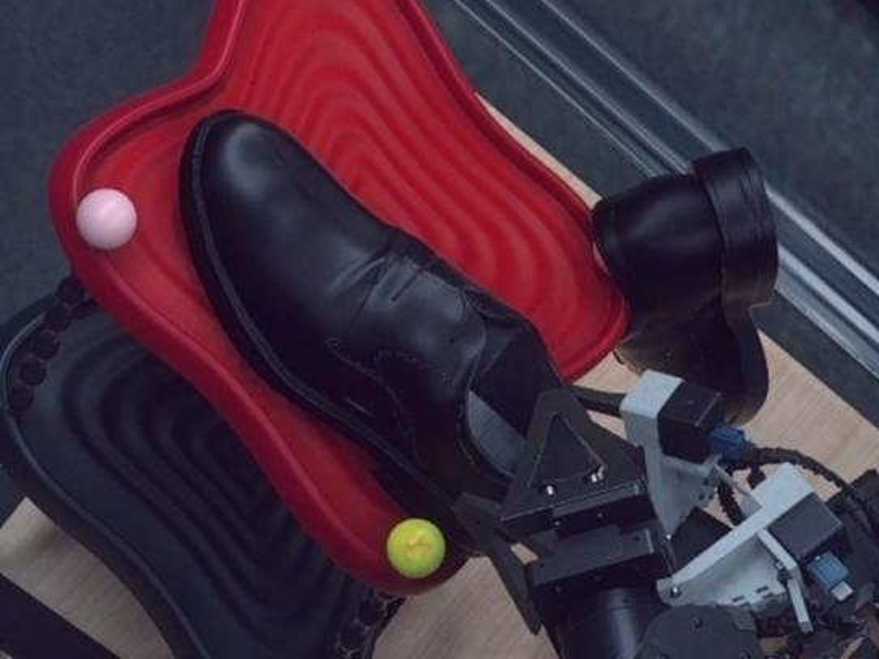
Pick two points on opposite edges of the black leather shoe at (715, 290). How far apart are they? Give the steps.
Actual size ≈ 8.8 cm
Edges: (627, 305), (776, 281)
Size in the image = √((776 - 627)² + (305 - 281)²) = 151 px
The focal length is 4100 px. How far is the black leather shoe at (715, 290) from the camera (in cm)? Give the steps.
Depth = focal length · actual size / size in the image = 4100 · 8.8 / 151 = 238.9 cm
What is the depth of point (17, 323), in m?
2.320
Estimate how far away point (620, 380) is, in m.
2.719
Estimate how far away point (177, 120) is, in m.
2.197
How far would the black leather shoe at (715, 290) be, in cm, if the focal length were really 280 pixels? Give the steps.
Depth = focal length · actual size / size in the image = 280 · 8.8 / 151 = 16.3 cm
